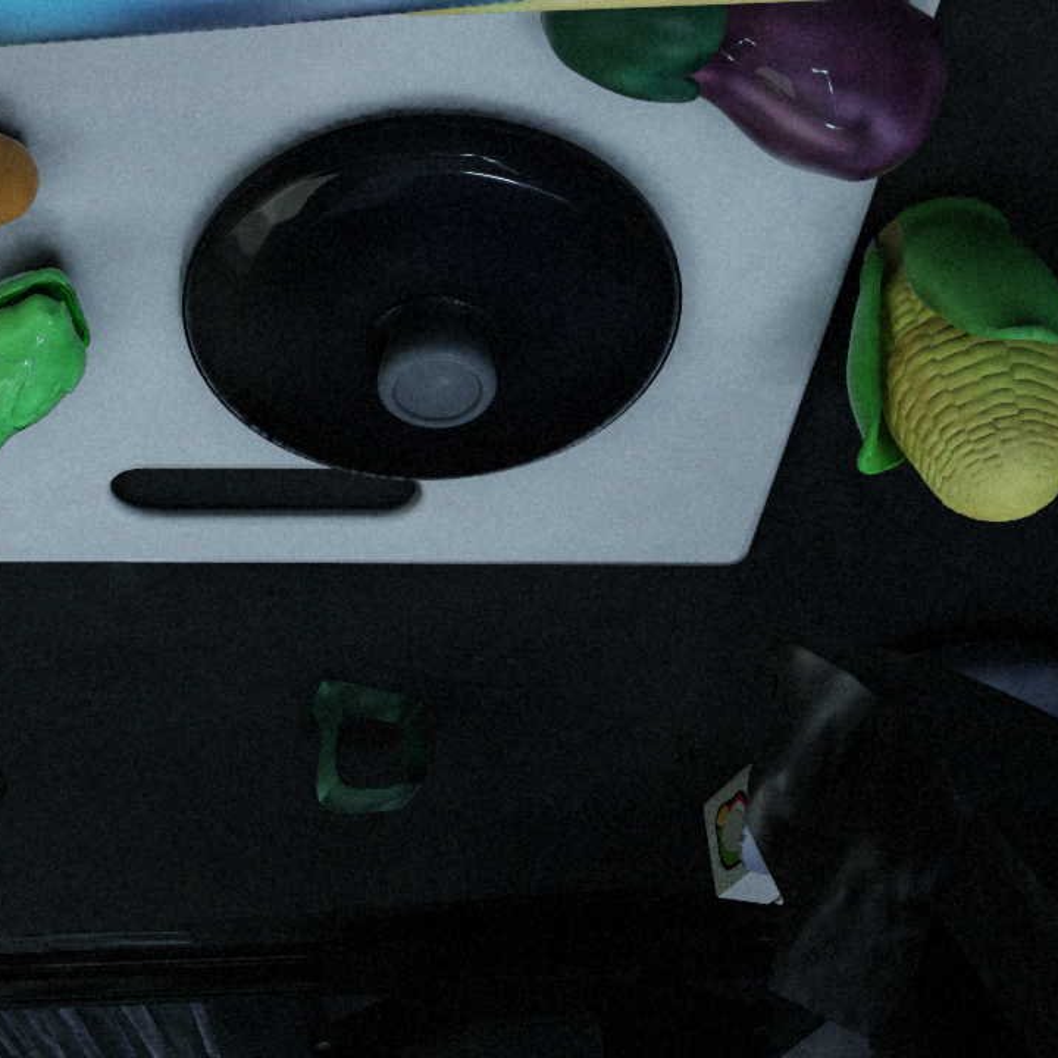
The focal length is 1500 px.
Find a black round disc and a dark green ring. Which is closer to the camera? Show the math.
Black round disc: at (375, 259), depth: about 32.7 cm
Dark green ring: at (404, 713), depth: about 51.6 cm
Compare the depths: 32.7 < 51.6
Closer to the camera: black round disc
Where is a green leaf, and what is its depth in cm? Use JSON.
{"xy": [991, 268], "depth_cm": 30.9}
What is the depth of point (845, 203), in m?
0.333
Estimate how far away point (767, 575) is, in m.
0.456
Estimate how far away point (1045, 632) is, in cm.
48.5
